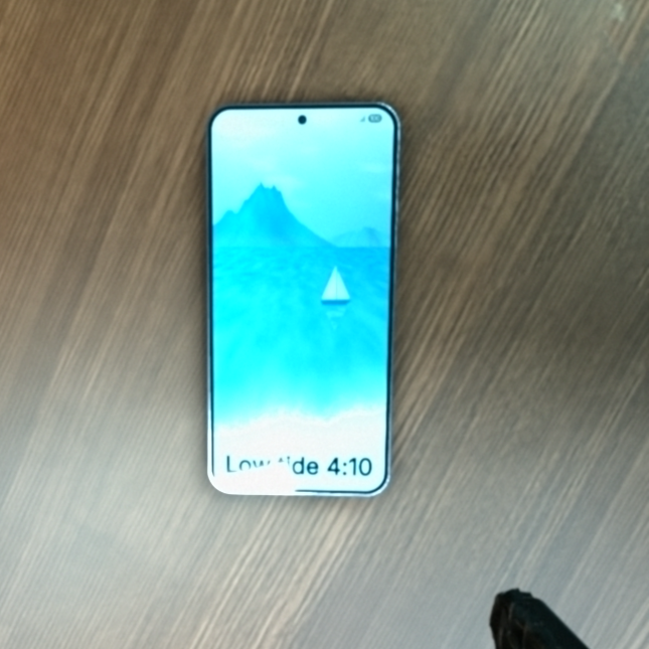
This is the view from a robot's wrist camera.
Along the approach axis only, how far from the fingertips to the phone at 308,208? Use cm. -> around 15.8 centimetres
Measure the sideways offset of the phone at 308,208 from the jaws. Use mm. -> 21 millimetres right
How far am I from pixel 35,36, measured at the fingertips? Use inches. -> around 8.8 inches
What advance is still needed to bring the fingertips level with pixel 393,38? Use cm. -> around 19.2 centimetres
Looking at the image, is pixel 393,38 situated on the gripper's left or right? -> right
